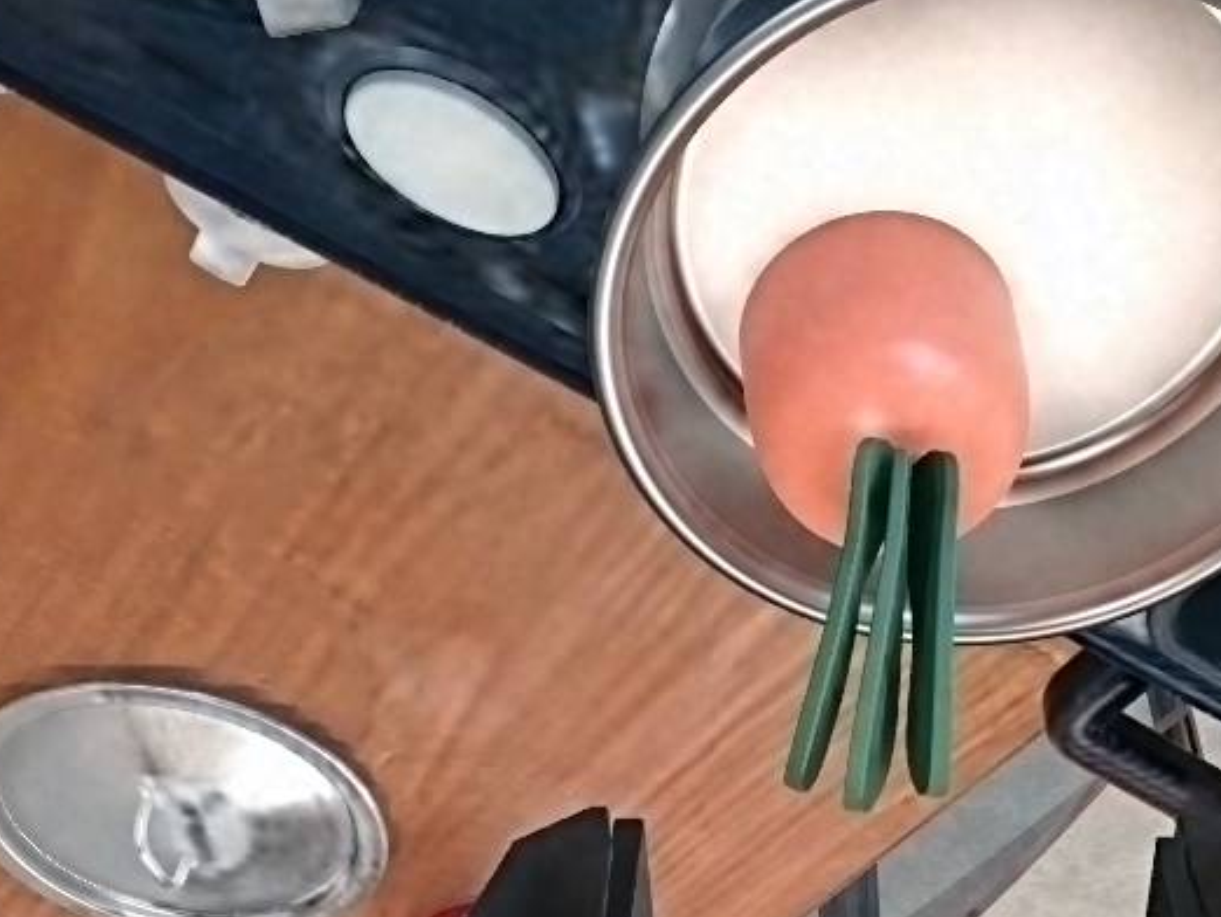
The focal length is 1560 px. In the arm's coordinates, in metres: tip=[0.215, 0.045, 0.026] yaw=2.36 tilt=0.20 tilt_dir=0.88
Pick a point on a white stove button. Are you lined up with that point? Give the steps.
White stove button: pixel (468, 178)
Where the gripper would land: (882, 717)
Error right in the image ≈ -0.052 m
Error up in the image ≈ 0.011 m
Image right, in the arm's axes = (cos(yaw), sin(yaw)) = (cos(2.36), sin(2.36)) = (-0.710, 0.704)
Image up, in the arm's axes = (-sin(yaw), cos(yaw)) = (-0.704, -0.710)
Move = error right × image right + error up × image up = -0.052 × (-0.710, 0.704) + 0.011 × (-0.704, -0.710) = (0.029, -0.044) m
New position = tip + move = (0.215, 0.045) + (0.029, -0.044) = (0.244, 0.001) m
Distance to move = √(0.029² + (-0.044)²) = 0.053 m
Lined up (within 0.02 m)? 0.053 ≥ 0.02, so no
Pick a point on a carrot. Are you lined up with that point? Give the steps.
Carrot: pixel (908, 328)
Where the gripper would land: (882, 717)
Error right in the image ≈ 0.005 m
Error up in the image ≈ 0.011 m
Image right, in the arm's axes = (cos(yaw), sin(yaw)) = (cos(2.36), sin(2.36)) = (-0.710, 0.704)
Image up, in the arm's axes = (-sin(yaw), cos(yaw)) = (-0.704, -0.710)
Move = error right × image right + error up × image up = 0.005 × (-0.710, 0.704) + 0.011 × (-0.704, -0.710) = (-0.011, -0.004) m
New position = tip + move = (0.215, 0.045) + (-0.011, -0.004) = (0.204, 0.041) m
Distance to move = √((-0.011)² + (-0.004)²) = 0.012 m
Lined up (within 0.02 m)? 0.012 < 0.02, so yes
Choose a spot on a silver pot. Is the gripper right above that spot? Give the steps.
Silver pot: pixel (957, 47)
Where the gripper would land: (882, 717)
Error right in the image ≈ 0.011 m
Error up in the image ≈ 0.032 m
Image right, in the arm's axes = (cos(yaw), sin(yaw)) = (cos(2.36), sin(2.36)) = (-0.710, 0.704)
Image up, in the arm's axes = (-sin(yaw), cos(yaw)) = (-0.704, -0.710)
Move = error right × image right + error up × image up = 0.011 × (-0.710, 0.704) + 0.032 × (-0.704, -0.710) = (-0.030, -0.015) m
New position = tip + move = (0.215, 0.045) + (-0.030, -0.015) = (0.185, 0.030) m
Distance to move = √((-0.030)² + (-0.015)²) = 0.034 m
Lined up (within 0.02 m)? 0.034 ≥ 0.02, so no
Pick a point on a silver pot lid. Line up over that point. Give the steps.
Silver pot lid: pixel (118, 798)
Where the gripper would land: (882, 717)
Error right in the image ≈ -0.167 m
Error up in the image ≈ -0.164 m
Image right, in the arm's axes = (cos(yaw), sin(yaw)) = (cos(2.36), sin(2.36)) = (-0.710, 0.704)
Image up, in the arm's axes = (-sin(yaw), cos(yaw)) = (-0.704, -0.710)
Move = error right × image right + error up × image up = -0.167 × (-0.710, 0.704) + (-0.164) × (-0.704, -0.710) = (0.234, -0.001) m
New position = tip + move = (0.215, 0.045) + (0.234, -0.001) = (0.449, 0.044) m
Distance to move = √(0.234² + (-0.001)²) = 0.234 m
Lined up to begin with (within 0.02 m)? 0.234 ≥ 0.02, so no
